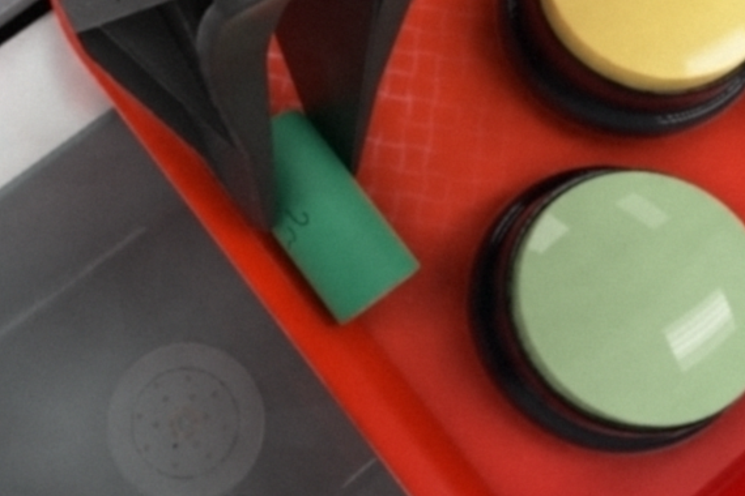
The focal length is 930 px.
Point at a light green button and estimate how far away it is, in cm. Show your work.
Position in the image: (642, 306)
Endpoints: (509, 199), (724, 413)
Span in pixels = √((724 − 509)² + (413 − 199)²) = 303 px
True span ≈ 8.2 cm
Distance = focal length × true span ÷ span in pixels = 930 × 8.2 ÷ 303 = 25.2 cm
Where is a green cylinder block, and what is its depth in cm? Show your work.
Position in the image: (347, 274)
Endpoints: (280, 242), (357, 184)
Span in pixels = √((357 − 280)² + (242 − 184)²) = 96 px
True span ≈ 2.8 cm
Distance = focal length × true span ÷ span in pixels = 930 × 2.8 ÷ 96 = 27.1 cm
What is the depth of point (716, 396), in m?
0.246
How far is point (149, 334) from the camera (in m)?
0.368
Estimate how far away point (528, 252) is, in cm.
25.6
